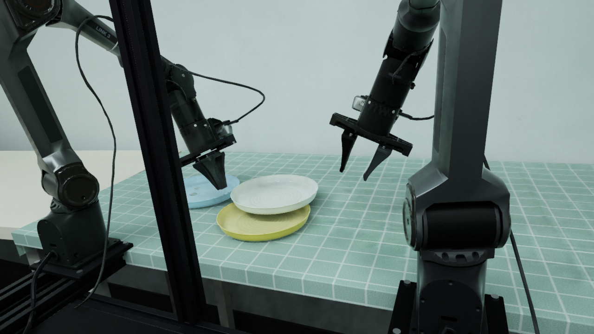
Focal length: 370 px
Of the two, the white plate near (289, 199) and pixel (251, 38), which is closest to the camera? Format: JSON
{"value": "white plate near (289, 199)"}
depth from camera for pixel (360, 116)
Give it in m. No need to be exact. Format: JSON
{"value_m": 0.63}
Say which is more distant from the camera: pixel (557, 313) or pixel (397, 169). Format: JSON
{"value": "pixel (397, 169)"}
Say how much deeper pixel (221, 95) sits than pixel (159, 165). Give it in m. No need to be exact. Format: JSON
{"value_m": 0.76}
